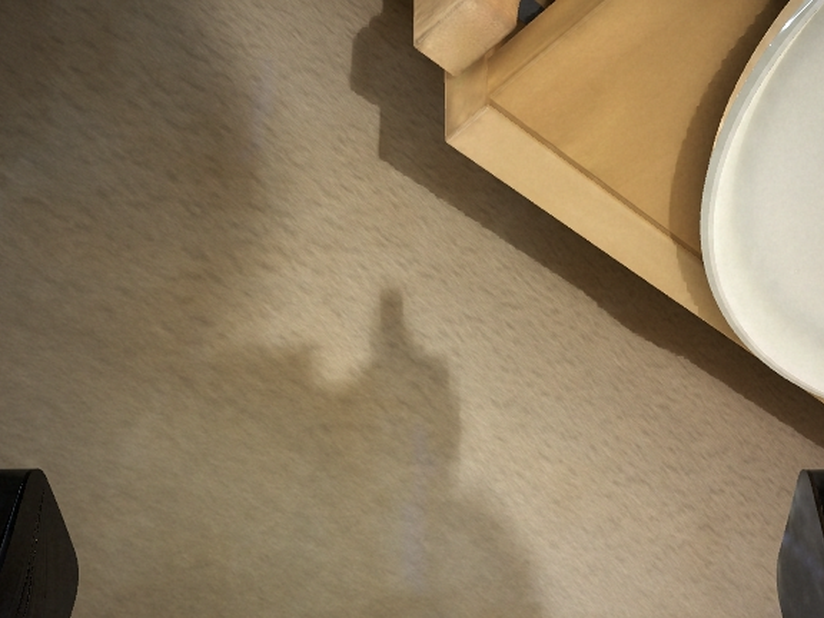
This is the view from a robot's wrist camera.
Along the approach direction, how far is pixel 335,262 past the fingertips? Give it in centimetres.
About 25.1 centimetres along the axis.
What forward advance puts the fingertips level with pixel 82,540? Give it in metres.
Close to 0.096 metres.
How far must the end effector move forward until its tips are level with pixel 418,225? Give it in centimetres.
30.4 centimetres or so.
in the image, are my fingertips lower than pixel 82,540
No.
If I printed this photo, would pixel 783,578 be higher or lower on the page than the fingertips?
In the photo, pixel 783,578 appears lower than the fingertips.
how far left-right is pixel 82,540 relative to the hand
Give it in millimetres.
My estimate is 102 millimetres to the left.
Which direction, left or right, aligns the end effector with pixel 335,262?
Looks like left.
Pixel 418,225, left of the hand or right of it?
Pixel 418,225? left.
